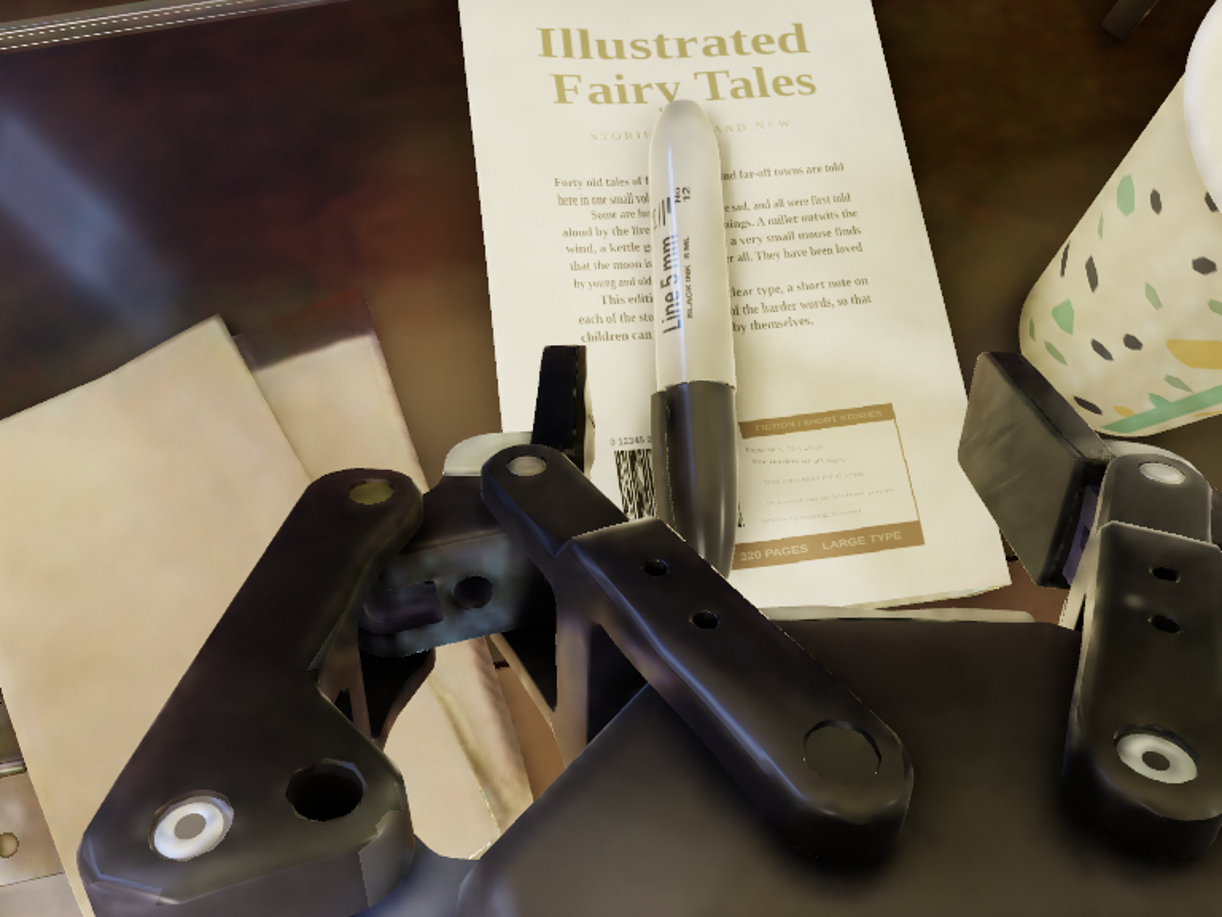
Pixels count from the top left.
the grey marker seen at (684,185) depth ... 25.6 cm
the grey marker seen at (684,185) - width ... 1.9 cm
